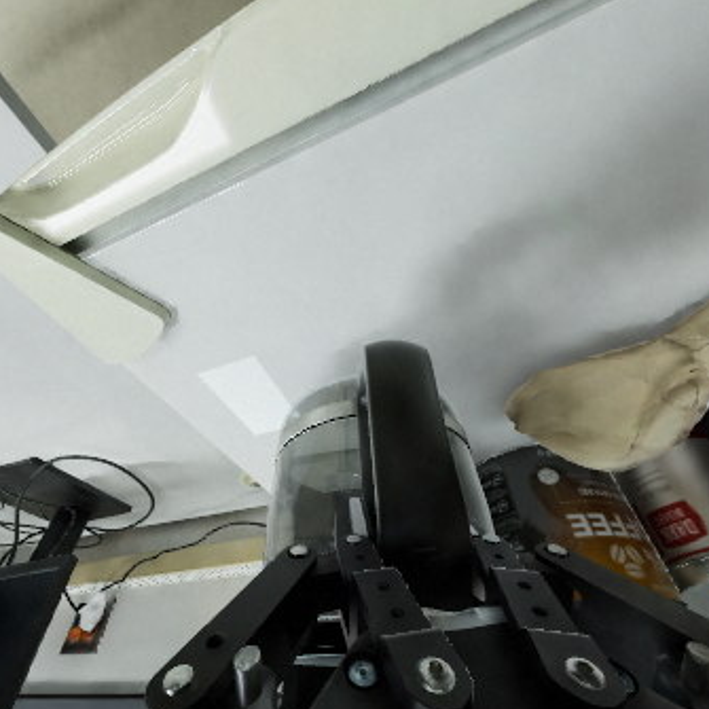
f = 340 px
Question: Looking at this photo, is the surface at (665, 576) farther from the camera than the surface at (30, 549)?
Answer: No

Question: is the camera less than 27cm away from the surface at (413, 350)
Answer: Yes

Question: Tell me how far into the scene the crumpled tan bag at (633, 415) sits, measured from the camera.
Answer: Around 25.2cm

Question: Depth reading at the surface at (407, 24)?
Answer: Around 17.5cm

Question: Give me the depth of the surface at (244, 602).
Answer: Around 7.3cm

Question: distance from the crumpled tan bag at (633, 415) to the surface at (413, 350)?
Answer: Around 20.1cm

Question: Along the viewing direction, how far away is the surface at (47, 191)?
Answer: Around 22.3cm

